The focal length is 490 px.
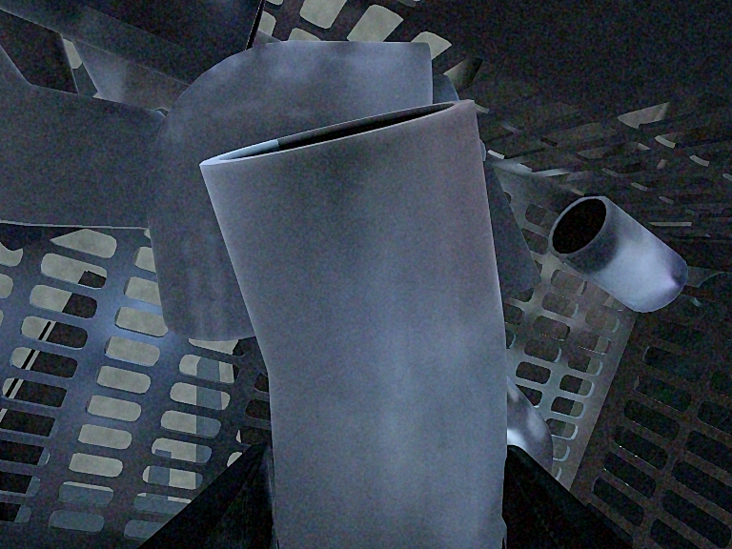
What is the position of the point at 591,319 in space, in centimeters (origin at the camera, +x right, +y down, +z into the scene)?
(23.1, 4.6, 50.3)

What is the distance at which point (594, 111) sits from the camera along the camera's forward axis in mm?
181

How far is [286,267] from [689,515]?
2.869 ft

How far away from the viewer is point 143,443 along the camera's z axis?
0.251 meters

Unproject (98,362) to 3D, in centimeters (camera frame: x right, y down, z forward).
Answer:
(-13.0, 4.3, 23.8)

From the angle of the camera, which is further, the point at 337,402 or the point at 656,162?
the point at 656,162

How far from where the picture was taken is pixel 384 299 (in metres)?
0.066

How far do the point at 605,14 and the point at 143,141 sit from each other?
0.146 m

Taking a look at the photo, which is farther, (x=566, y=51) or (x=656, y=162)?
(x=656, y=162)

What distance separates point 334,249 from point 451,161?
0.020 m

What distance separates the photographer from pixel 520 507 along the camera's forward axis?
0.075 meters

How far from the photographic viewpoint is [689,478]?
725mm

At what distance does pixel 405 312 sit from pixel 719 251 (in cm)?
30.5

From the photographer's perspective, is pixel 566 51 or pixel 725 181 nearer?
pixel 566 51

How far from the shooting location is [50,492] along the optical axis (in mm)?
242

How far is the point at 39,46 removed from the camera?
0.596ft

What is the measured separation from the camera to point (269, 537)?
0.087m
